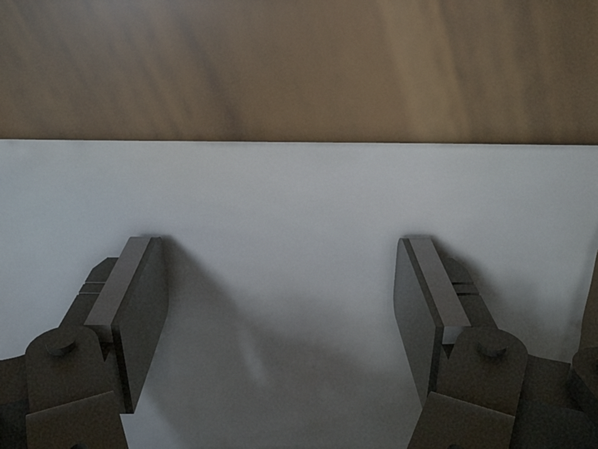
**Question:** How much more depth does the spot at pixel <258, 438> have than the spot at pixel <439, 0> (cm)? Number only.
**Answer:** 5.7

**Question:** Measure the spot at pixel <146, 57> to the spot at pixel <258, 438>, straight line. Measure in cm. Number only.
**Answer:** 11.2

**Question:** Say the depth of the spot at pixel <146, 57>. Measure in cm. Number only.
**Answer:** 12.9

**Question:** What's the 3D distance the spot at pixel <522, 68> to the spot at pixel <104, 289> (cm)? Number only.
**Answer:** 9.8

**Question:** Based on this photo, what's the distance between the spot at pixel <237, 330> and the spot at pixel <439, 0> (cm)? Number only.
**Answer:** 9.3

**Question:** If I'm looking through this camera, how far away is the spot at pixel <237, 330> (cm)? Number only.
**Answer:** 16.2

